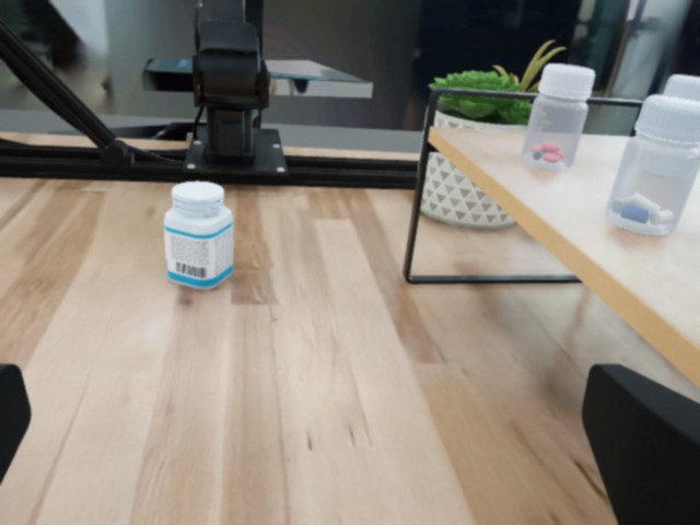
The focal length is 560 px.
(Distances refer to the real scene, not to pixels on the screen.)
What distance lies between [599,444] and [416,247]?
1.703 ft

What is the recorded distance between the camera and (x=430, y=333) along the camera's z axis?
0.448 m

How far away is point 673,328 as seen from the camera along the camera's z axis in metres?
0.198

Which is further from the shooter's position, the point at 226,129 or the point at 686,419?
the point at 226,129

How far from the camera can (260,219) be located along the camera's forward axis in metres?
0.621

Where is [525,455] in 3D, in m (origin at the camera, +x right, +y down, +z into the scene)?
(0.106, 0.117, 0.338)

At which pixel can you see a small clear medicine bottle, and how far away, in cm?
(661, 185), 26.2 cm

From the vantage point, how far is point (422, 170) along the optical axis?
0.466m

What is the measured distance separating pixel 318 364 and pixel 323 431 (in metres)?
0.066

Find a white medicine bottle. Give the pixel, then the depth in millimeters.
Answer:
(191, 257), 457 millimeters

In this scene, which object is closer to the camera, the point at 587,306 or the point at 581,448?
the point at 581,448

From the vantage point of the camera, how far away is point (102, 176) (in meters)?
0.678

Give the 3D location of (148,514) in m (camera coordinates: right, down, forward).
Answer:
(-0.101, 0.126, 0.278)

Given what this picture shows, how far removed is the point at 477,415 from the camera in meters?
0.366

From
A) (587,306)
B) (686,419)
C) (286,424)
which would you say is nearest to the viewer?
(686,419)

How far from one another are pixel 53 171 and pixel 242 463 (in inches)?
20.27

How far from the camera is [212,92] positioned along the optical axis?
0.651 metres

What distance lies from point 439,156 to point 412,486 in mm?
409

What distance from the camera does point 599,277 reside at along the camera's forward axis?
0.782ft
